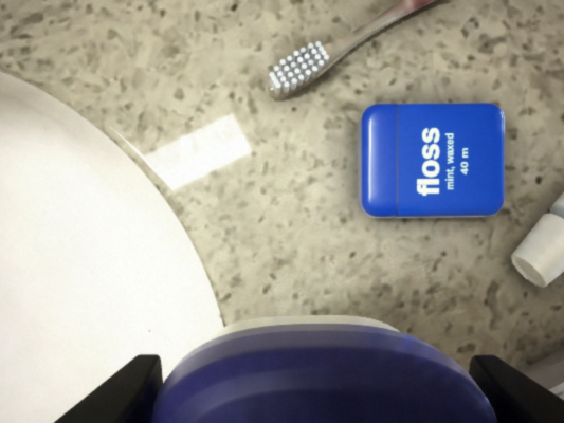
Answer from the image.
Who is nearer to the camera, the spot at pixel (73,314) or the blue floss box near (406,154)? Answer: The blue floss box near (406,154)
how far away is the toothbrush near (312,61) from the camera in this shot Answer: 20.9 centimetres
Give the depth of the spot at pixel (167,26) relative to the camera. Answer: 22.5 centimetres
